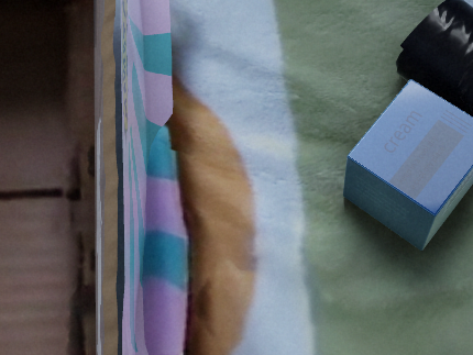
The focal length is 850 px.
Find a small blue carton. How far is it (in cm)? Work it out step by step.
Pixel: (391, 161)
Endpoints: (375, 218), (455, 105)
Size in the image = sqrt((455 - 375)^2 + (218 - 105)^2) = 138 px
True size ≈ 5.0 cm
Depth = focal length * true size / size in the image = 850 * 5.0 / 138 = 30.8 cm
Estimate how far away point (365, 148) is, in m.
0.285
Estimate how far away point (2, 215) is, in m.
0.296
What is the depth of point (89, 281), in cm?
28.5
